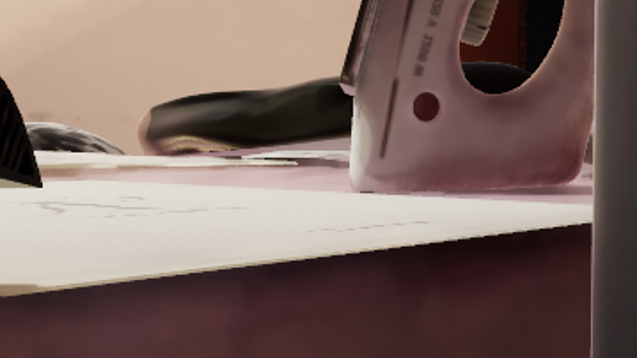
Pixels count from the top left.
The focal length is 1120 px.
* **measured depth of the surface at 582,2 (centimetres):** 53.0
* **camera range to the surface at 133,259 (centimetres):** 22.1
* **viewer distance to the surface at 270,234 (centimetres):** 27.4
